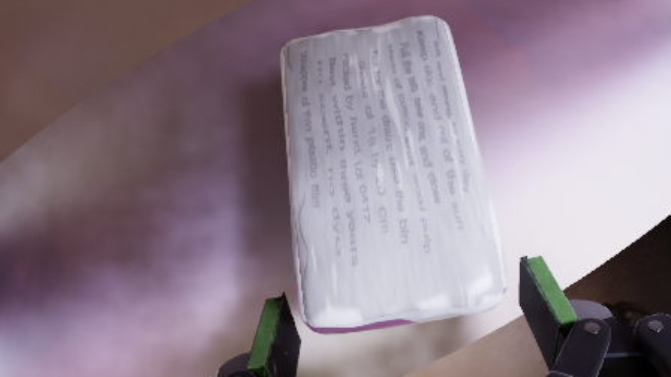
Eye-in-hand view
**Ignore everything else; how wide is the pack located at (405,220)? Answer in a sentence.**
I'd estimate 5.8 centimetres.

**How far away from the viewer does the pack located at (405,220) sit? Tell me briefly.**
Looks like 11.6 centimetres.

